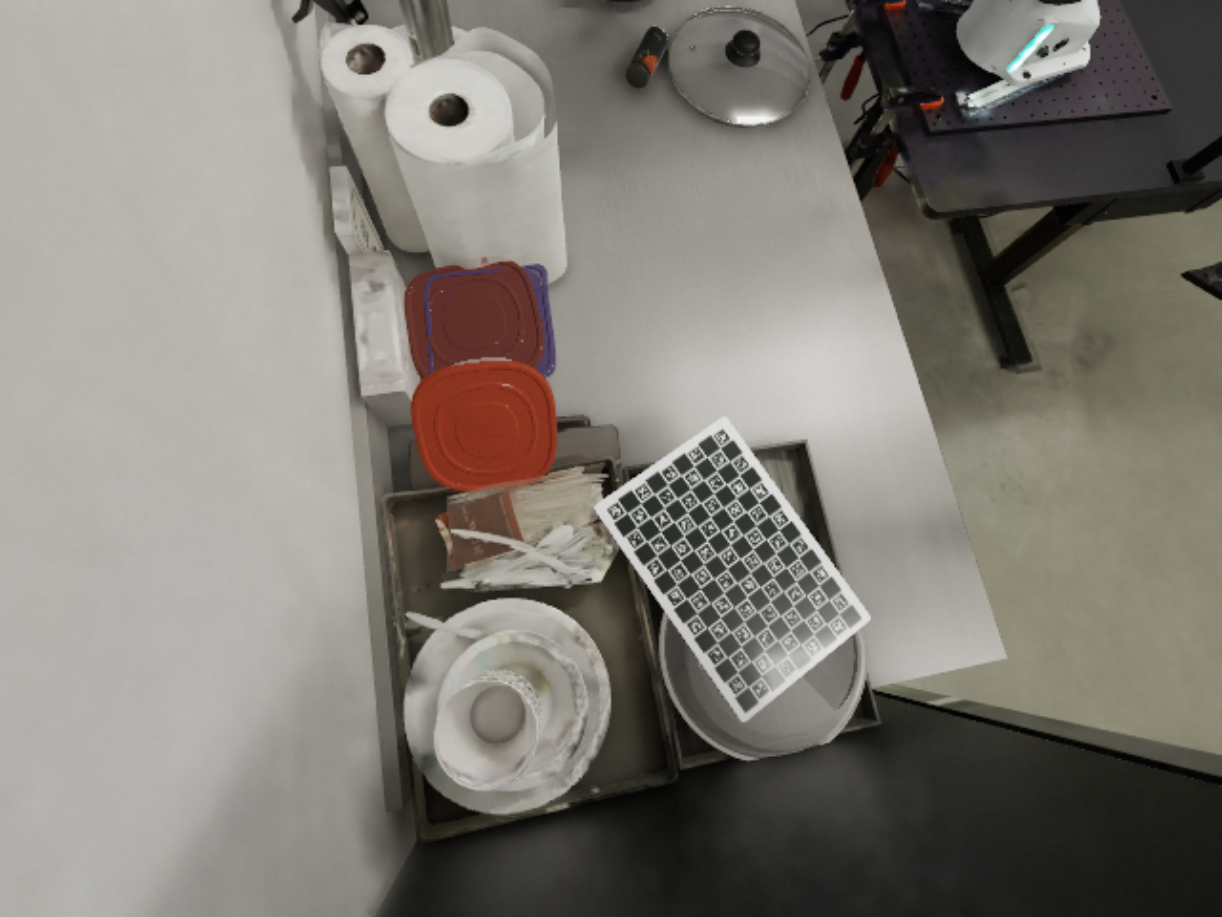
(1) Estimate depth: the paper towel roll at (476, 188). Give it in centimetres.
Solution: 65.9 centimetres
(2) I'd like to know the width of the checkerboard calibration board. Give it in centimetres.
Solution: 19.9 centimetres
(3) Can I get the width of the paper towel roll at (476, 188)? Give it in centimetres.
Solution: 16.9 centimetres
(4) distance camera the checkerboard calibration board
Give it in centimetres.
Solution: 72.2 centimetres
